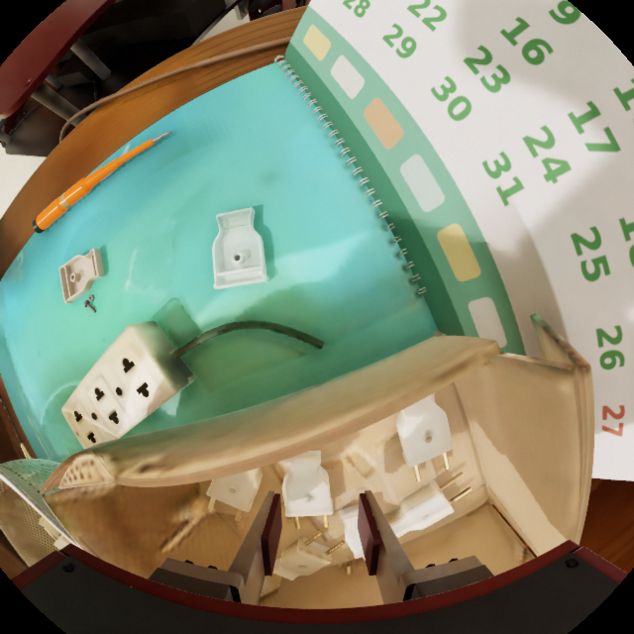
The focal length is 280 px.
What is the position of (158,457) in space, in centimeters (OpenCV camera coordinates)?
(-4.4, 3.9, 6.2)

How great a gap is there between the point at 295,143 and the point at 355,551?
261mm

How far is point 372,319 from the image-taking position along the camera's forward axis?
148mm

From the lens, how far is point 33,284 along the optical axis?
145 mm

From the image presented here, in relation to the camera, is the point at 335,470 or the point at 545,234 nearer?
the point at 545,234

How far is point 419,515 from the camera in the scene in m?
0.14

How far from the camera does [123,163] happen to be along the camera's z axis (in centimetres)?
14.0

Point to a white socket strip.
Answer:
[143, 383]

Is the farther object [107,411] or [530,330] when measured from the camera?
[107,411]

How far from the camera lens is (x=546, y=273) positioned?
0.279 ft

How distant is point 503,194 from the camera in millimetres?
86

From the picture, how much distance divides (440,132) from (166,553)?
249 millimetres

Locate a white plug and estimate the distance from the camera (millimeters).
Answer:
[301, 486], 136 millimeters

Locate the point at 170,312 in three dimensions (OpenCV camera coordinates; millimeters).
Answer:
(-85, -3, 148)

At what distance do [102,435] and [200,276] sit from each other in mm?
119

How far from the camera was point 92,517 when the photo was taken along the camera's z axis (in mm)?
75

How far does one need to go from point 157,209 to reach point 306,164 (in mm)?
95

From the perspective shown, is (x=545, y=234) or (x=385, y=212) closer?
(x=545, y=234)

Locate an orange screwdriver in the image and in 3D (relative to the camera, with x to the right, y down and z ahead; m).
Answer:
(73, 193), at (-0.173, -0.088, 0.131)

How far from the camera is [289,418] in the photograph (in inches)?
2.72
